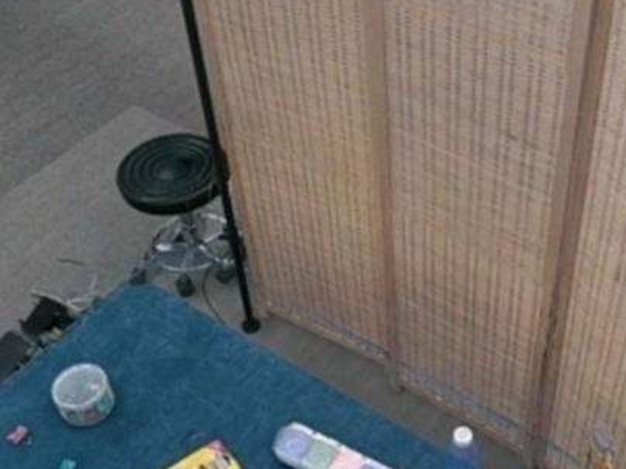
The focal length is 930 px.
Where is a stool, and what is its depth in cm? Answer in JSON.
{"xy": [163, 161], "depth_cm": 283.5}
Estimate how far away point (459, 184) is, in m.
2.01
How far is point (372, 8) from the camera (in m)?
1.82
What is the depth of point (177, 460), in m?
1.75
